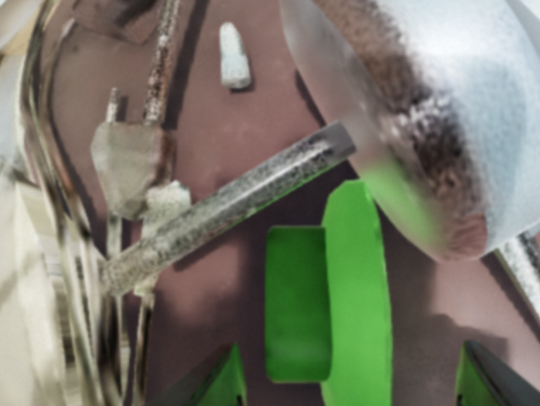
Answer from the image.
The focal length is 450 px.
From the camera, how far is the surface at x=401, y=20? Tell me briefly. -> Looks like 62 mm.
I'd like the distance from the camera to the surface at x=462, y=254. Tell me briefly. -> About 82 mm from the camera.
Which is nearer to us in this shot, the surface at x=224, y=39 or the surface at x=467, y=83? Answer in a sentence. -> The surface at x=467, y=83 sits closer.
